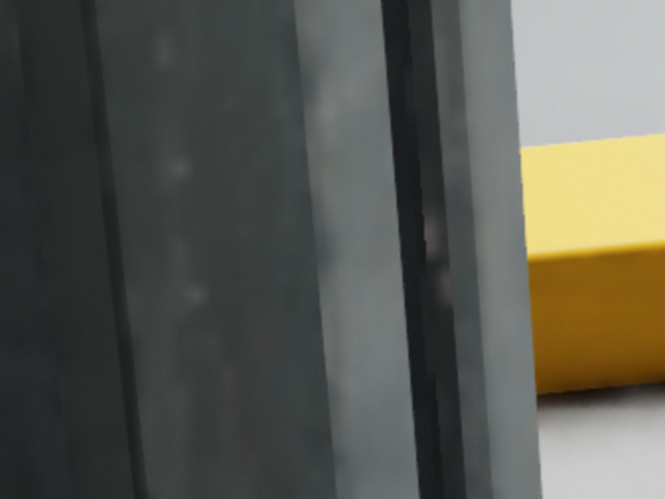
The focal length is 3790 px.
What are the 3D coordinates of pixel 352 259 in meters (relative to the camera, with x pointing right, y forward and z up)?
(0.001, 0.171, 0.000)

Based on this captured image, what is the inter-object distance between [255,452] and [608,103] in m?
0.251

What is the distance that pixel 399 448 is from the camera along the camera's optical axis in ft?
0.588

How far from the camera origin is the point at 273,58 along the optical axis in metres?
0.164

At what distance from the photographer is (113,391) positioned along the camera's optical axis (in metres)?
0.185

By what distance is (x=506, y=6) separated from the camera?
0.190 meters

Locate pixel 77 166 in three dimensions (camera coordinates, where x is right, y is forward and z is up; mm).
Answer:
(-12, 181, 4)

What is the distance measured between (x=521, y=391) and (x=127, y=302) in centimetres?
3.2

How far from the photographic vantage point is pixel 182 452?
174 millimetres

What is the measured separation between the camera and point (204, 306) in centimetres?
17.1

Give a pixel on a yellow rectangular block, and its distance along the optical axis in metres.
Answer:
[598,217], 0.351 metres

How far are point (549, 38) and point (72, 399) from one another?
0.852 ft

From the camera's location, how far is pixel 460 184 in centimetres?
18.6

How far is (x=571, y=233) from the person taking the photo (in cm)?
34.8

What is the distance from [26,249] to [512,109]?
0.027 meters
